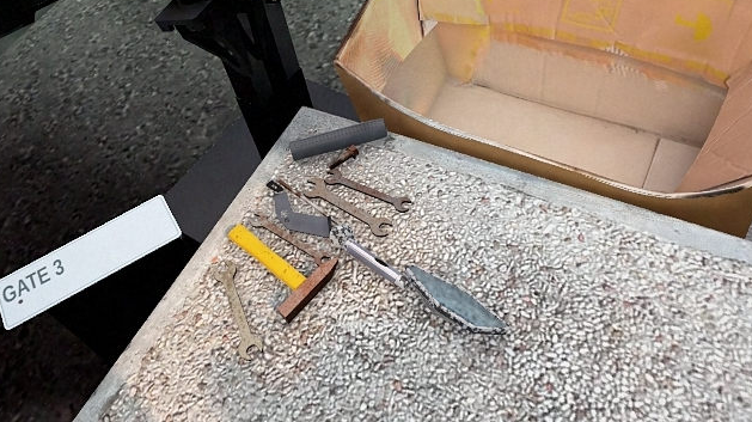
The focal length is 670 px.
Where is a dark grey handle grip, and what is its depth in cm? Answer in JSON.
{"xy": [346, 134], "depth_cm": 86.6}
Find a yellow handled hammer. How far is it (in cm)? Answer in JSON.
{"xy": [325, 273], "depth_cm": 76.2}
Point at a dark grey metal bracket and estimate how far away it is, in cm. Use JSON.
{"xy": [317, 222], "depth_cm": 81.8}
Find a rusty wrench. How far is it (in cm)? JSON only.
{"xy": [371, 220], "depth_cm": 80.9}
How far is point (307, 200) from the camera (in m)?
0.84
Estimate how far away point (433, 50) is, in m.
1.19
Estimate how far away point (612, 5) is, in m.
1.00
